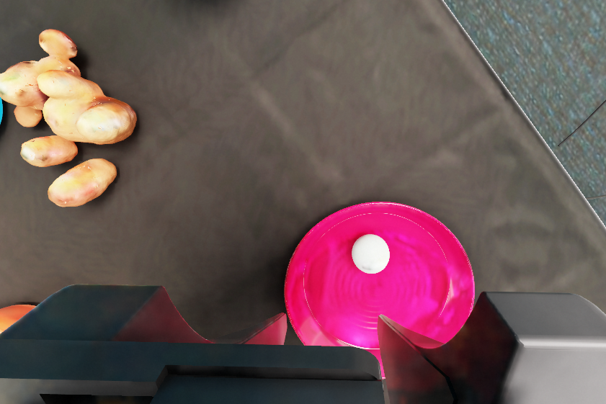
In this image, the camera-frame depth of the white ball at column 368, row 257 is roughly 23 centimeters.
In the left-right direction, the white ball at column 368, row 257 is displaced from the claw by 3 centimeters right.
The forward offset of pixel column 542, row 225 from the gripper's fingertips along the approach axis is 12 centimeters.
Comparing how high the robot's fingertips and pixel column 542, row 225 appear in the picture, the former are lower.
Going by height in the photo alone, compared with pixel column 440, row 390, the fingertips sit higher.
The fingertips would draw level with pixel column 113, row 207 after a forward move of 13 centimeters.
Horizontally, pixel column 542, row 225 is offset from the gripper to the right.
